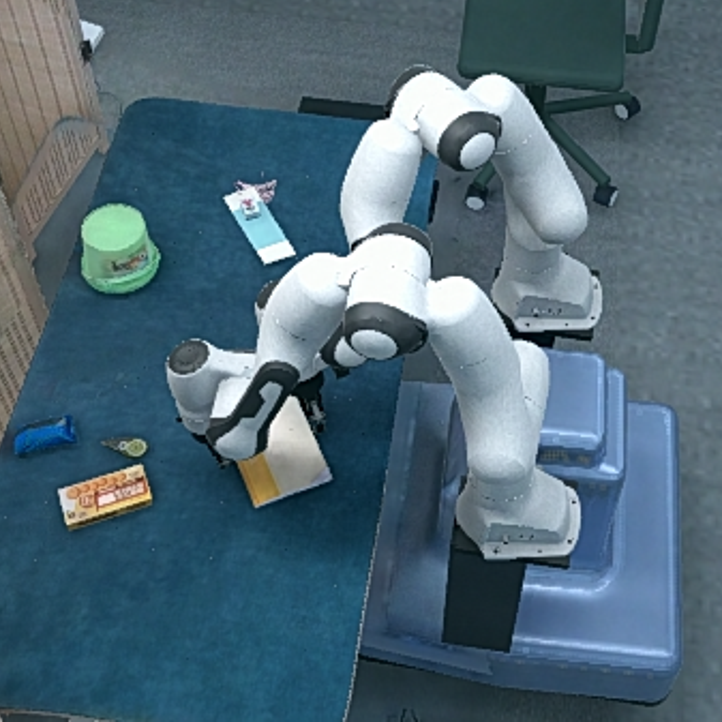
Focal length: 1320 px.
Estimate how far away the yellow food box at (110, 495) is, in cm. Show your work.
True size ≈ 15.0 cm
Edge pixels: (62, 510), (147, 484)
Size in the image = √((147 - 62)² + (510 - 484)²) = 89 px
Distance from the camera = focal length × true size / size in the image = 1320 × 15.0 / 89 = 222.5 cm
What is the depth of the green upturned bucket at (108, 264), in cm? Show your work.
True size ≈ 17.7 cm
Edge pixels: (121, 203), (121, 292)
Size in the image = 292 - 203 = 89 px
Distance from the camera = focal length × true size / size in the image = 1320 × 17.7 / 89 = 262.5 cm
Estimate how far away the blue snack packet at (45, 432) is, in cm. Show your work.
True size ≈ 10.1 cm
Edge pixels: (15, 439), (72, 427)
Size in the image = √((72 - 15)² + (439 - 427)²) = 58 px
Distance from the camera = focal length × true size / size in the image = 1320 × 10.1 / 58 = 229.9 cm
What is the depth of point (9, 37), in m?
3.203
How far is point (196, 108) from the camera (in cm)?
295.5
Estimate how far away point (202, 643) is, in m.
2.193
